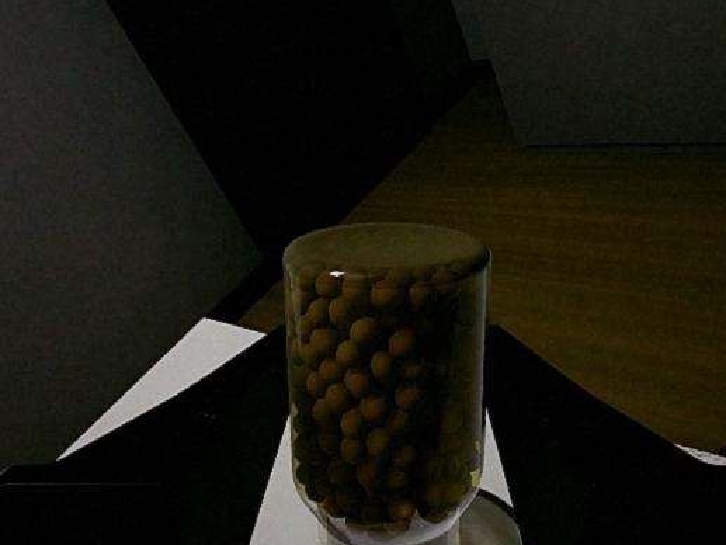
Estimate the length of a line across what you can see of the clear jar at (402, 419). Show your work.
Real size ≈ 4.4 cm
Edges: (291, 419), (485, 419)
Size in the image = 485 - 291 = 194 px
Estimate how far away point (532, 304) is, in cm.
148.7
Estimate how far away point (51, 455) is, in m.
1.542
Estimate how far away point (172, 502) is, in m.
0.098
